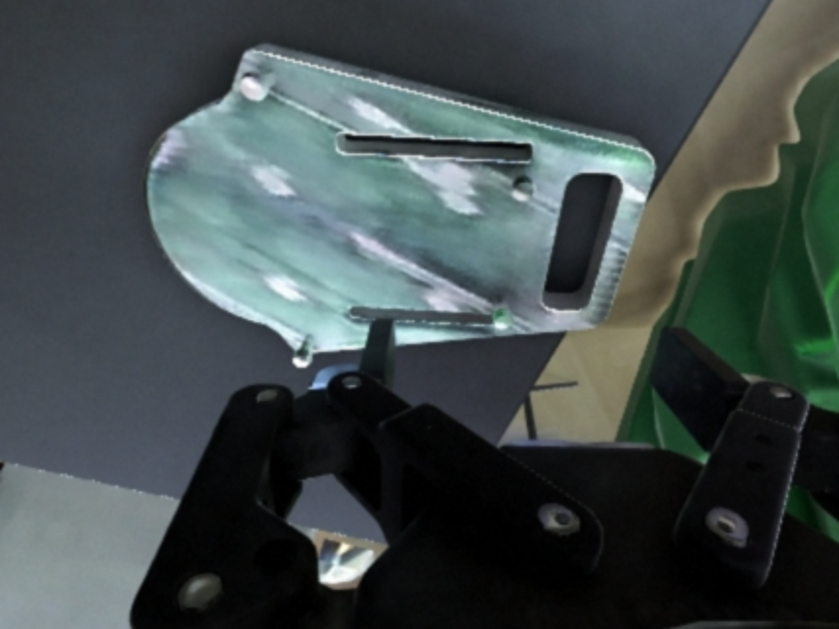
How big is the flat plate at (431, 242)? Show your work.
Real size ≈ 27.9 cm
Opposite edges: (144, 169), (616, 290)
Size in the image = √((616 - 144)² + (290 - 169)²) = 487 px
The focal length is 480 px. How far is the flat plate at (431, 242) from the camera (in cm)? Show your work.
Distance = focal length · real size / size in the image = 480 · 27.9 / 487 = 27.5 cm
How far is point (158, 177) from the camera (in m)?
0.265
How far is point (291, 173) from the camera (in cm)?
26.0
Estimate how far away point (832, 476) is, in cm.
11.0
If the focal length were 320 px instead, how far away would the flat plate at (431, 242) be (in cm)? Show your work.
Distance = focal length · real size / size in the image = 320 · 27.9 / 487 = 18.3 cm
